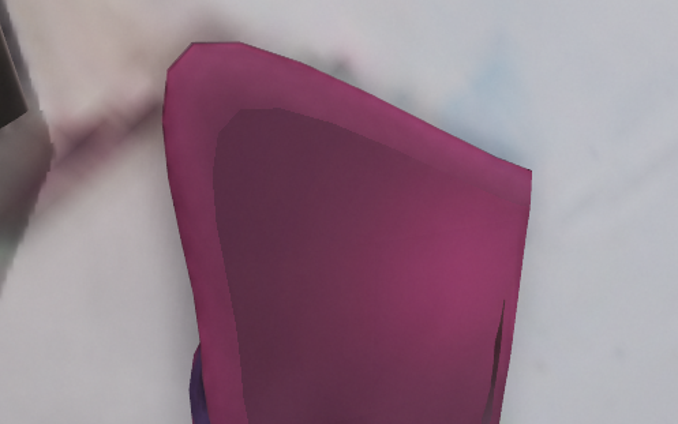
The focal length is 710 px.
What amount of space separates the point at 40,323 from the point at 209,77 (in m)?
0.07

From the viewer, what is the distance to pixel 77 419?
159 mm

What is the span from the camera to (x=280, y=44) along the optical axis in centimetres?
13.6

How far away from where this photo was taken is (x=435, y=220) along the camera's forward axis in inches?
5.91

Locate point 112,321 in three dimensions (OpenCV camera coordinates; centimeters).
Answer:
(-4.9, 2.4, 15.1)

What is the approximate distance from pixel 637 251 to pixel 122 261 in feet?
0.41

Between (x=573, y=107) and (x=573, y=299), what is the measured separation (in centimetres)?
5.1

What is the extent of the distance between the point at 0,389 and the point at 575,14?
145 millimetres

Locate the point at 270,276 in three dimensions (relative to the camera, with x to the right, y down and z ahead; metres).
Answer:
(-0.014, 0.013, 0.141)

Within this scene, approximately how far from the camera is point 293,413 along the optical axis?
0.504 ft

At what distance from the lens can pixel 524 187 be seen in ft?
0.52

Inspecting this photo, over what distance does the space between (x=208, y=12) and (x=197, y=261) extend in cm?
4.7

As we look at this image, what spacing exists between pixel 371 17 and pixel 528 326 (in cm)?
9.0

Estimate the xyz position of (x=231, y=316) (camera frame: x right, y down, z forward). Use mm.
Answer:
(-22, 21, 141)

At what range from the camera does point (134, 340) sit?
154 mm

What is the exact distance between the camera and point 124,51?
0.423ft

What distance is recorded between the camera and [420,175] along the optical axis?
0.15m

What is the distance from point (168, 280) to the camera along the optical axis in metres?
0.15
